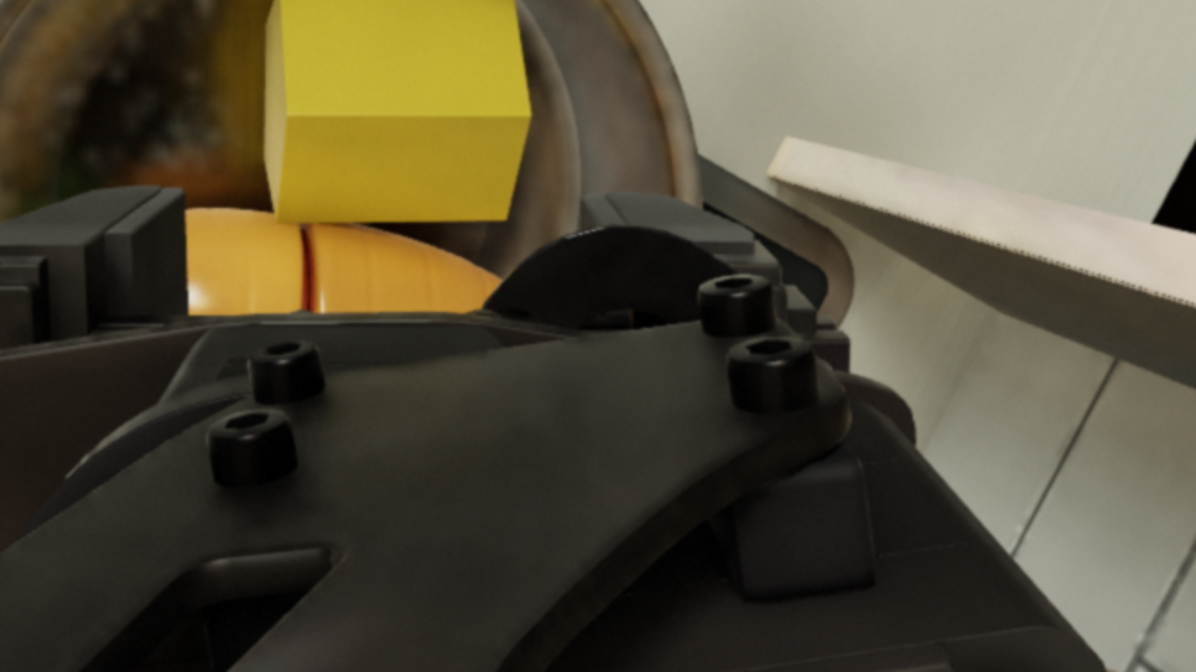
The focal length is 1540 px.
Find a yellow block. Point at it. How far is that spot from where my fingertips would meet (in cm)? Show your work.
Where the fingertips would meet: pixel (384, 272), depth ≈ 20.1 cm
Yellow block: pixel (346, 135), depth ≈ 24.8 cm
Forward = object depth − fingertip depth = 24.8 − 20.1 = 4.7 cm
Right of the fingertips ≈ -0.8 cm
Down from the fingertips ≈ -1.7 cm
Total distance = √(forward² + right² + down²) = √(4.7² + (-0.8)² + (-1.7)²) = 5.1 cm
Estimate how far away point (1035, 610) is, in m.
0.061
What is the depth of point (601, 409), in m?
0.069
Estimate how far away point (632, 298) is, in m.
0.146
